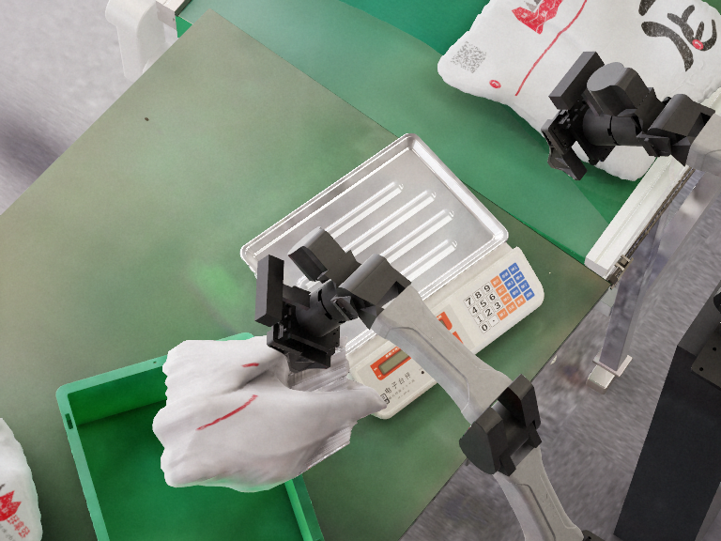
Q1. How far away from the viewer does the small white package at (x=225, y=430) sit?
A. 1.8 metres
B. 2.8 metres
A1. B

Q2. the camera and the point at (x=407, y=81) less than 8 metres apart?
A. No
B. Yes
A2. B

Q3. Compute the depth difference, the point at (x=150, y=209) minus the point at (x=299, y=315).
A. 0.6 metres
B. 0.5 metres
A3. B

